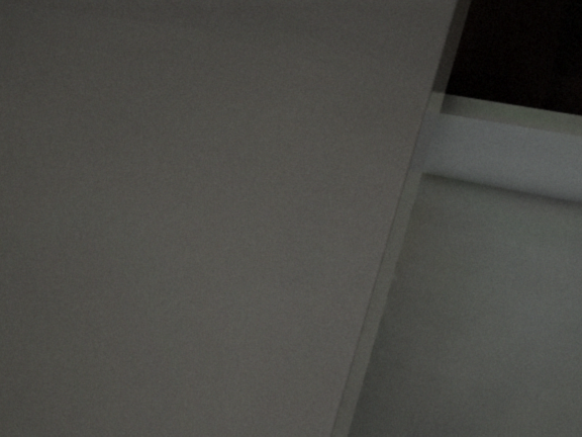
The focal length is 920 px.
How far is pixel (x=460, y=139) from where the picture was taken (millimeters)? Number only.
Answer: 562
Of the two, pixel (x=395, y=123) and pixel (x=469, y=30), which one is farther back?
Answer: pixel (x=469, y=30)
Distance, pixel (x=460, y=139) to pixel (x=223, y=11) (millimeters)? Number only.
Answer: 162
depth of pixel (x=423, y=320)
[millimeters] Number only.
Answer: 583
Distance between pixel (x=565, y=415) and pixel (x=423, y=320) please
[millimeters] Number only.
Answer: 101
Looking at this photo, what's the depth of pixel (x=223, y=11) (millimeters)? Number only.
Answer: 519
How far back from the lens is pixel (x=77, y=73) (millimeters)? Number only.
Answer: 523
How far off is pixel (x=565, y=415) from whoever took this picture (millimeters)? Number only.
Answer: 542
